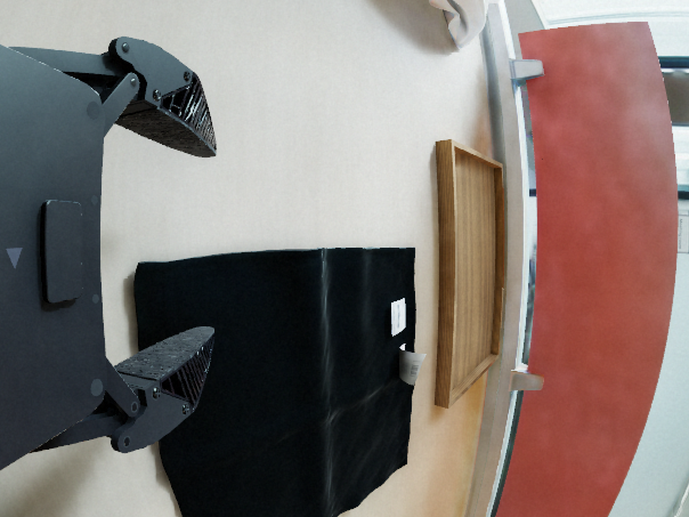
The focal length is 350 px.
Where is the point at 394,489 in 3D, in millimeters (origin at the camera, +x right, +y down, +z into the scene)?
(71, 334, 426)

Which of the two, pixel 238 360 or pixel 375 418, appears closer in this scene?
pixel 238 360

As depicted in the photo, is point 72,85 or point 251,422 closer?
point 72,85

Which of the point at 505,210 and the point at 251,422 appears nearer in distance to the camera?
the point at 251,422

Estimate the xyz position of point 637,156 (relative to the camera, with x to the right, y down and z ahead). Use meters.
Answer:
(0.551, -0.199, 0.476)

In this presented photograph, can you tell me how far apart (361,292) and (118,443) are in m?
0.267

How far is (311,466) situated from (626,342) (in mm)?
633

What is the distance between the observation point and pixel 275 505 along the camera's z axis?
26.3cm

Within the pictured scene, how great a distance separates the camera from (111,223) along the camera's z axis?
175mm

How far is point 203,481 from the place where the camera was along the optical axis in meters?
0.212

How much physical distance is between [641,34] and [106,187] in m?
0.869

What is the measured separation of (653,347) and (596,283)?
18.5 centimetres

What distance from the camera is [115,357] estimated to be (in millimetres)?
177

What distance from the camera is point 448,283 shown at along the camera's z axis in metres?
0.463

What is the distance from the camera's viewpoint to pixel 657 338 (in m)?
0.470

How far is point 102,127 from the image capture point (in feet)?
0.221

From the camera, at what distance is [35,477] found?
0.124 meters

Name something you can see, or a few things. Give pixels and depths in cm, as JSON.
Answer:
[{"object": "wooden tray wall", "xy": [499, 258], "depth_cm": 63.1}, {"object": "black towel", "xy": [310, 356], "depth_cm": 28.4}]
